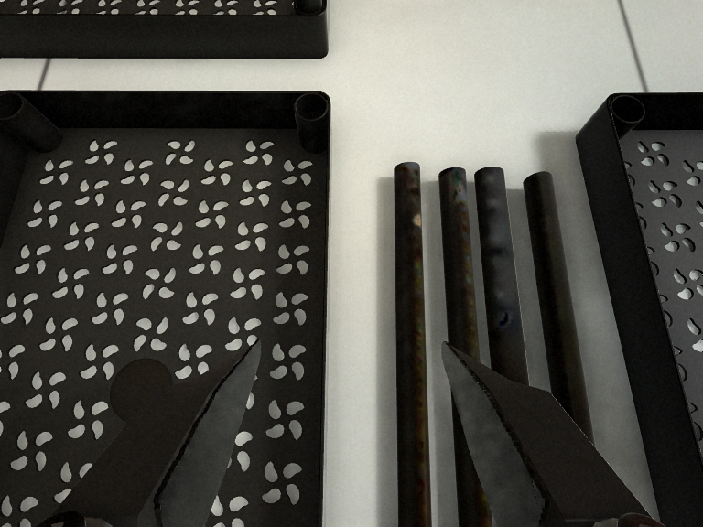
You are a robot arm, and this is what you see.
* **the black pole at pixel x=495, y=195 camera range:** 10 inches
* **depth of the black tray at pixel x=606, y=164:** 10 inches
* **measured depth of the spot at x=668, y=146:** 11 inches
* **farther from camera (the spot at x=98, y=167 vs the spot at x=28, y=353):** the spot at x=98, y=167
